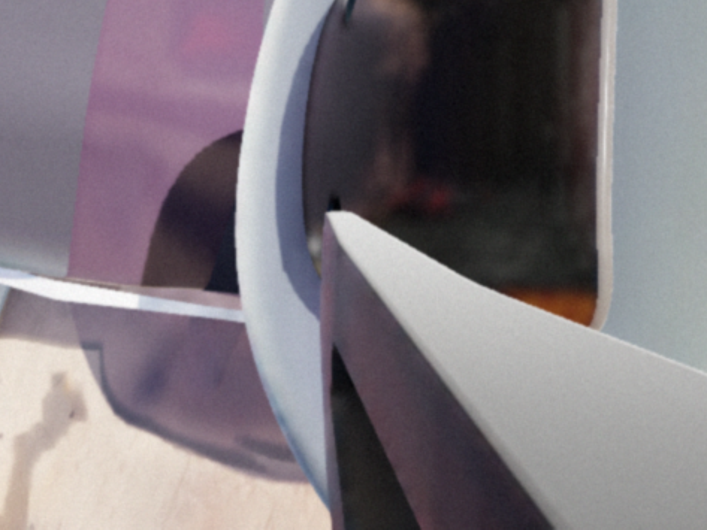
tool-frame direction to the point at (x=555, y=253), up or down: down
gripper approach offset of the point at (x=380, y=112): 140 mm
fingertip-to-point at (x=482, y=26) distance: 124 mm
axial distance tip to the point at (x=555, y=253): 64 mm
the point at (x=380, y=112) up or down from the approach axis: down
